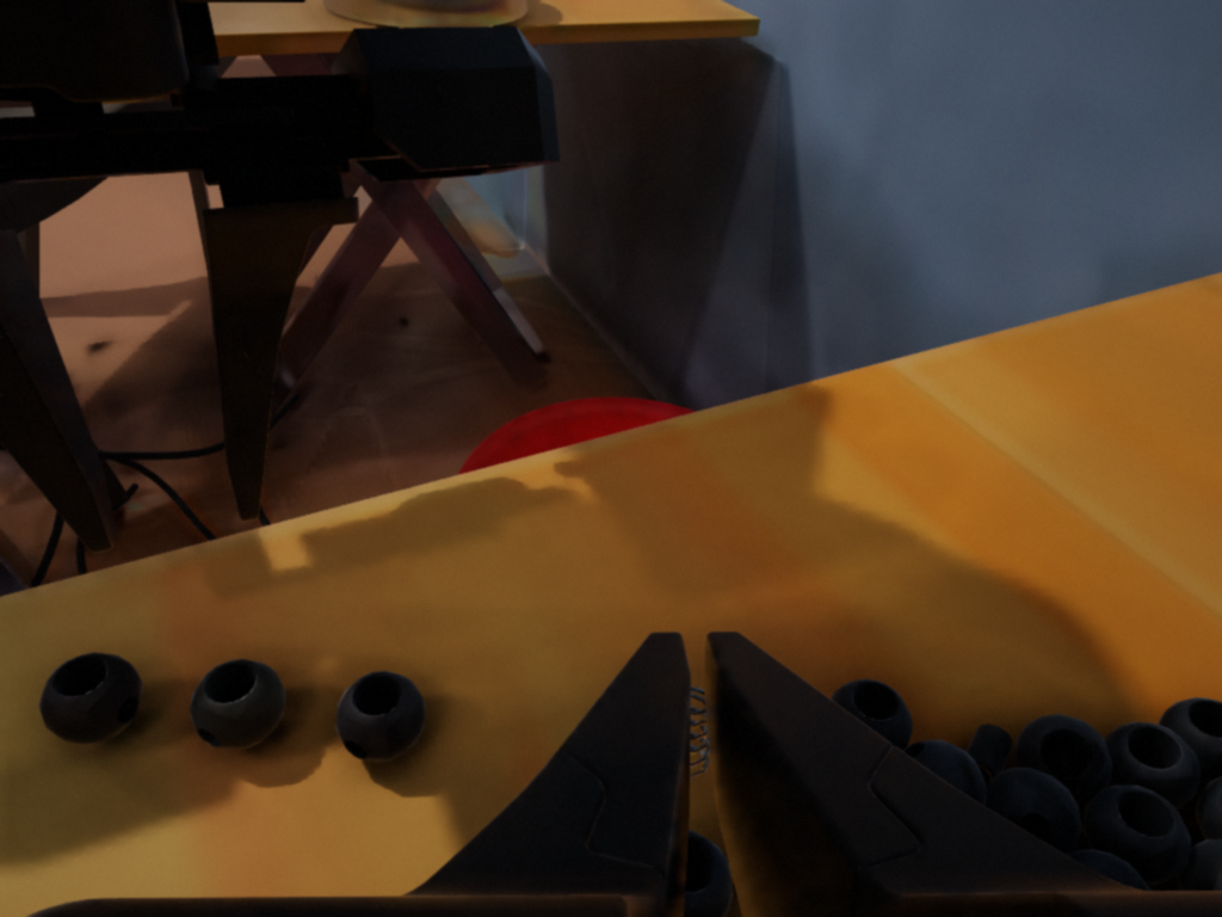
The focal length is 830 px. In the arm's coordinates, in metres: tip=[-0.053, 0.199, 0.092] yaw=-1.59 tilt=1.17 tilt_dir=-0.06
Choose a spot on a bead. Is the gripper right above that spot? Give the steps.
Bead: pixel (221, 712)
Where the gripper would land: (645, 876)
Offset right in the image ≈ -0.083 m
Offset up in the image ≈ 0.027 m
Image right, in the arm's axes = (cos(yaw), sin(yaw)) = (cos(-1.59), sin(-1.59)) = (-0.019, -1.000)
Image up, in the arm's axes = (-sin(yaw), cos(yaw)) = (1.000, -0.019)
Move = offset right × image right + offset up × image up = -0.083 × (-0.019, -1.000) + 0.027 × (1.000, -0.019) = (0.029, 0.082) m
Goal = tip + move = (-0.053, 0.199) + (0.029, 0.082) = (-0.024, 0.281) m
Length of the move = √(0.029² + 0.082²) = 0.087 m
Lined up (within 0.02 m)? 0.087 ≥ 0.02, so no
